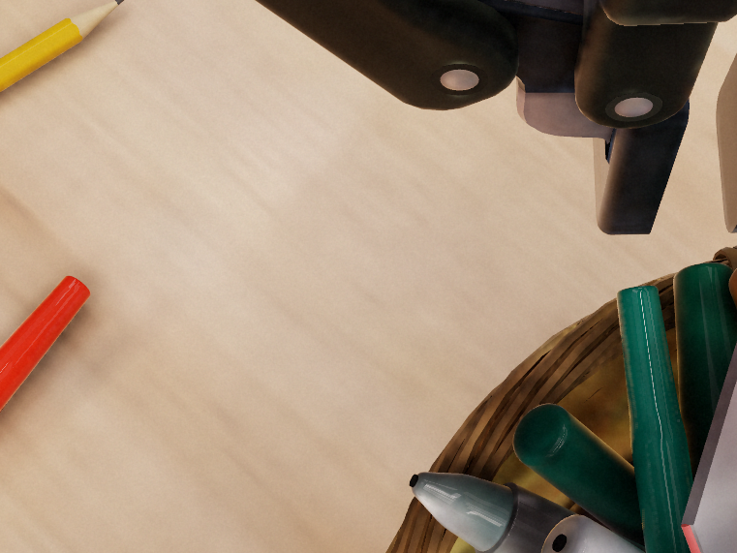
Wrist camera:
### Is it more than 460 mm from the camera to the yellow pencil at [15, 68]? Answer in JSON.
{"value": false}

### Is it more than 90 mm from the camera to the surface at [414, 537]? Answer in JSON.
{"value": true}

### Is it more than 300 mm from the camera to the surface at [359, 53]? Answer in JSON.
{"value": false}

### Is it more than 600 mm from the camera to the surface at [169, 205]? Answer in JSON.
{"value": false}

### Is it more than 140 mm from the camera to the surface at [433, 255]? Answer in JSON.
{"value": true}

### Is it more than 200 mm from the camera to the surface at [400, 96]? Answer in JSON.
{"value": false}

